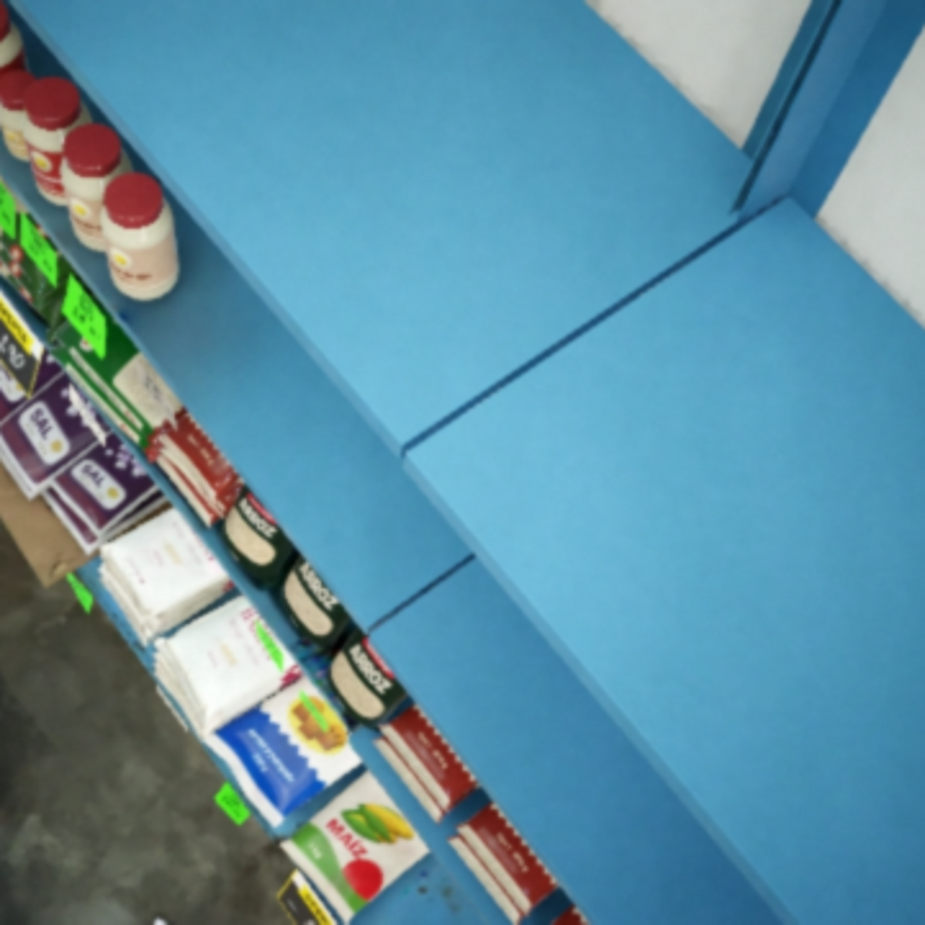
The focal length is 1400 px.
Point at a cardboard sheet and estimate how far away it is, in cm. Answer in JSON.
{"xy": [37, 530], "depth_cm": 228.7}
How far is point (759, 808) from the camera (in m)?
0.930
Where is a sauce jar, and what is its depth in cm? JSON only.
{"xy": [150, 229], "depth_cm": 144.4}
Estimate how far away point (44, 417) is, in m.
2.305
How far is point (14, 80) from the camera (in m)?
1.540
